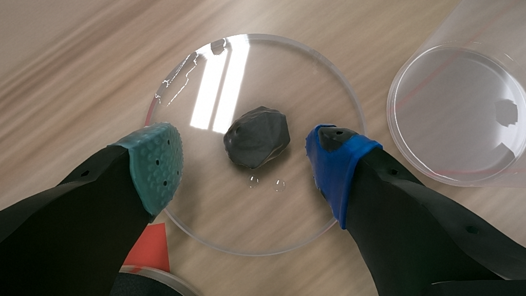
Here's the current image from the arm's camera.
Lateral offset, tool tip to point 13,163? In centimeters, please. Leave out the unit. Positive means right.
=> -10.0
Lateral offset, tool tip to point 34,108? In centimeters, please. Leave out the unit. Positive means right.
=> -9.4
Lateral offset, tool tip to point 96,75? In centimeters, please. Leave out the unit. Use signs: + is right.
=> -6.8
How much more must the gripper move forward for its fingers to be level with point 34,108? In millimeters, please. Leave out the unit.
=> 27
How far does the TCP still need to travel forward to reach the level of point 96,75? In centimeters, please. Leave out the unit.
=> 3.8
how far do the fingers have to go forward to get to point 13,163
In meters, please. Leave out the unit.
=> 0.009
